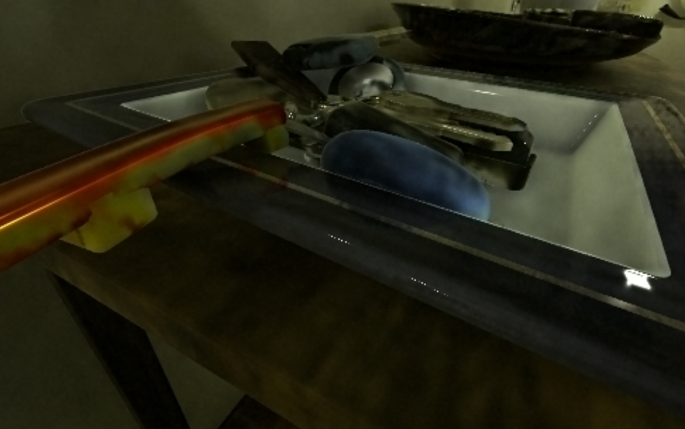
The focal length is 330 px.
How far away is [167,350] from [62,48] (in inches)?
8.61

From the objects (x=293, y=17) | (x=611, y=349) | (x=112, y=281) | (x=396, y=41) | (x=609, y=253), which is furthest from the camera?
(x=396, y=41)

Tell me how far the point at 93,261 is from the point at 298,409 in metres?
0.06

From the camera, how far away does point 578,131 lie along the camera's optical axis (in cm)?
11.8

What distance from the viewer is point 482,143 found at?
0.271 ft

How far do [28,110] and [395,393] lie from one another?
112 mm

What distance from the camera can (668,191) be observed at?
56 millimetres

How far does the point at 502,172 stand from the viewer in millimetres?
97

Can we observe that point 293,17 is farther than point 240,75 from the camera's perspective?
Yes

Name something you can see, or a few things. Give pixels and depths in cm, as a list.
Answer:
- dark dish (440, 33): 28.8 cm
- blue key tag (386, 154): 5.3 cm

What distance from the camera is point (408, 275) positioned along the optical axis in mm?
39

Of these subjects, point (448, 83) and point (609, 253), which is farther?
point (448, 83)

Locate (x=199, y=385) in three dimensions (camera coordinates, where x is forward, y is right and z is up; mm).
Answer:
(327, -127, -155)

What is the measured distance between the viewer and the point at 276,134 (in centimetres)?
6.8

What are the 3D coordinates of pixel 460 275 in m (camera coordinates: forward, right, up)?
(0.038, 0.014, -0.007)

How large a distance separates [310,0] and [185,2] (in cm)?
13.3

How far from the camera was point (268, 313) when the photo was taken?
0.07 meters

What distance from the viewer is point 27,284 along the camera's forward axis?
0.603 ft
